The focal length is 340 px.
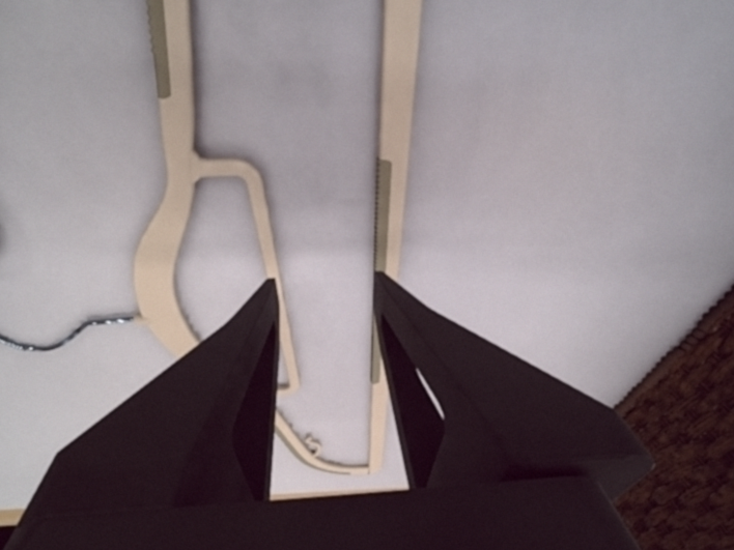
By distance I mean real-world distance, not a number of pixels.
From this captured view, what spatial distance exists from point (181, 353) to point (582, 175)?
0.213 metres

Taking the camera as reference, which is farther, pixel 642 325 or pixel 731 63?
pixel 642 325

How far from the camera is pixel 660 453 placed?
0.865ft

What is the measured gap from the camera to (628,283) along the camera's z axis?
0.676 ft

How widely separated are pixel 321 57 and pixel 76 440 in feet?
0.387

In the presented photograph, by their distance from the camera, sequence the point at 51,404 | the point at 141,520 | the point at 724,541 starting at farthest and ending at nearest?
the point at 724,541, the point at 51,404, the point at 141,520

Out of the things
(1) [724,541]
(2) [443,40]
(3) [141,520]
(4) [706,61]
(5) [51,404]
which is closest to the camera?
(3) [141,520]

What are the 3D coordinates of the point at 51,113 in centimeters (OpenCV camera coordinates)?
(-11.0, -5.6, 10.2)

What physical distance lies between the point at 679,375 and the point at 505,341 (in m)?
0.121

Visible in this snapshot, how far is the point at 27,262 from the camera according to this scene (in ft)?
0.441

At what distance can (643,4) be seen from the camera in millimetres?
118

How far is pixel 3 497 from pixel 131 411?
387 mm

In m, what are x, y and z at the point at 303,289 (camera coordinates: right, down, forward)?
(-0.035, 0.006, 0.171)

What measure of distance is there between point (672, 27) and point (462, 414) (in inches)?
5.99

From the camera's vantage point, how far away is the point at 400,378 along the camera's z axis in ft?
0.338

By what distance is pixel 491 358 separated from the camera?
0.065 m

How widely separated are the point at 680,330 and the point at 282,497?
38.4 cm

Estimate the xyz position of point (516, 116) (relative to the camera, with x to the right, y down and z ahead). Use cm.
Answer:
(5.4, -6.1, 13.4)

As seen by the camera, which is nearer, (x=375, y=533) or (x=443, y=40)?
(x=375, y=533)

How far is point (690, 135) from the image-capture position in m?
0.153

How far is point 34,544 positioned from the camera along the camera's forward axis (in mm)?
34

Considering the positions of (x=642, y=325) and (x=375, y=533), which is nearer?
(x=375, y=533)

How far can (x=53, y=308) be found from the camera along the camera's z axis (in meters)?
0.152
